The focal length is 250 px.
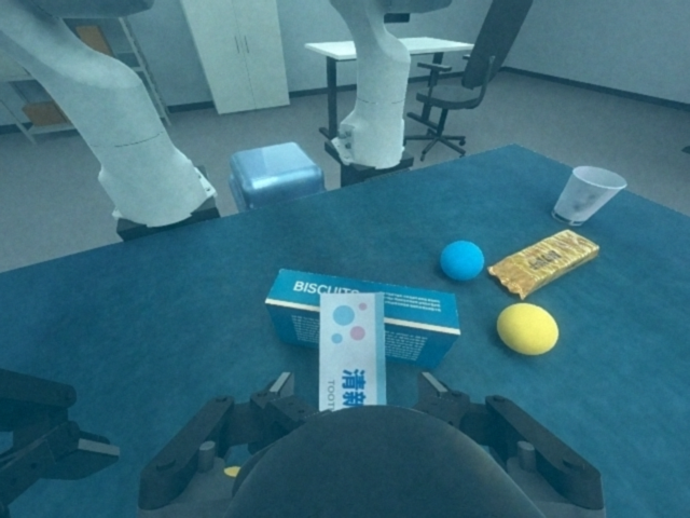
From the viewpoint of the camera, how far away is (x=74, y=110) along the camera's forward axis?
1.121ft

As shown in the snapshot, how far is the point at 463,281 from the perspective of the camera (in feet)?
1.333

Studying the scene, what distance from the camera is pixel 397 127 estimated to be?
590mm

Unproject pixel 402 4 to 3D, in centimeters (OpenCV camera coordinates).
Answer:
(10.2, -45.1, 44.5)

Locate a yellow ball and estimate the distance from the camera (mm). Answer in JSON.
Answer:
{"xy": [518, 323], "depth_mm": 297}

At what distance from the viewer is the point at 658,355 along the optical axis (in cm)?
32.4

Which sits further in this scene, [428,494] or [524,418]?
[524,418]

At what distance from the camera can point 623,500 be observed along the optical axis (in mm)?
230

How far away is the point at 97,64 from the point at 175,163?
0.483 ft

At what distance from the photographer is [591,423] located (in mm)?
271

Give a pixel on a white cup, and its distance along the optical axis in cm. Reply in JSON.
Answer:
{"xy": [576, 195], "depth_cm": 47.1}

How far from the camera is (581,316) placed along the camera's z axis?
362mm

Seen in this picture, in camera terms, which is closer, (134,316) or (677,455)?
(677,455)

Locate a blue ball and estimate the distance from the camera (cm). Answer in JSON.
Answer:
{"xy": [459, 261], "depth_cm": 37.0}

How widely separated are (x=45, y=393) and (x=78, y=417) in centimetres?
22.7

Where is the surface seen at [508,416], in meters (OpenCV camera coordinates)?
(0.070, 0.067, 0.108)

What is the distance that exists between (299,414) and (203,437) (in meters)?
0.035

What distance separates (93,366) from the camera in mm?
309

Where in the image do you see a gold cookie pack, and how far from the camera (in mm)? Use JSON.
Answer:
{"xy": [576, 253], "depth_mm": 401}

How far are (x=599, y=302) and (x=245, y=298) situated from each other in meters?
0.537
